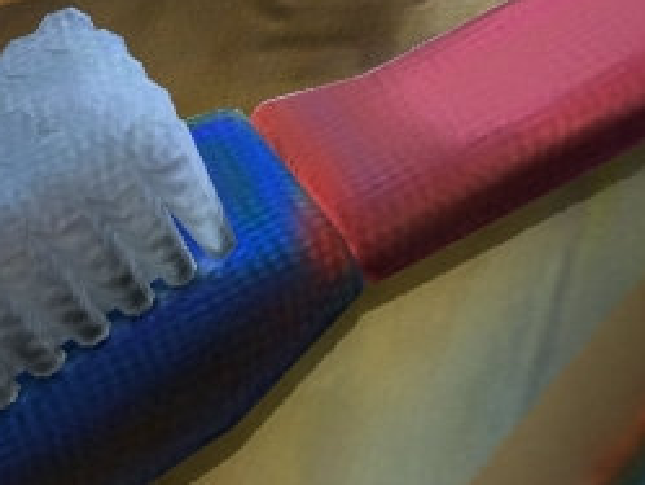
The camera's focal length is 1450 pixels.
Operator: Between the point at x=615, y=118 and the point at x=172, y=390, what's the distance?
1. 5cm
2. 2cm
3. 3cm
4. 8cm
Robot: 1
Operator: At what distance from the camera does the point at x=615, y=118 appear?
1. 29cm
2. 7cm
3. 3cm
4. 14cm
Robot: 4
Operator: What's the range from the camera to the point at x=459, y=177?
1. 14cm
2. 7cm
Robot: 1
